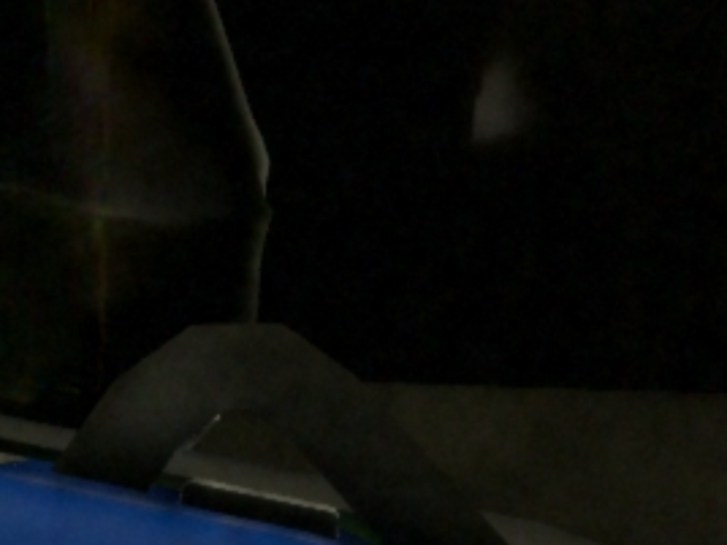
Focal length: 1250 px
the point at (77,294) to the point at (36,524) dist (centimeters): 20
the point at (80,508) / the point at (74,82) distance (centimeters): 18
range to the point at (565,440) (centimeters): 37
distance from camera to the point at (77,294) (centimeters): 29
